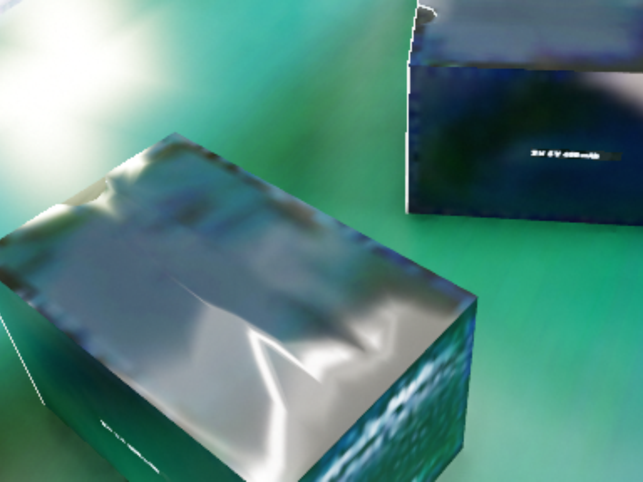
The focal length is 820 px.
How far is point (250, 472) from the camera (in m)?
0.168
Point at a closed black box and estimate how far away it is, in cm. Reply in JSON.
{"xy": [238, 355], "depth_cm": 19.0}
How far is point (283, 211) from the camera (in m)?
0.227
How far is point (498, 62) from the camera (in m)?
0.280
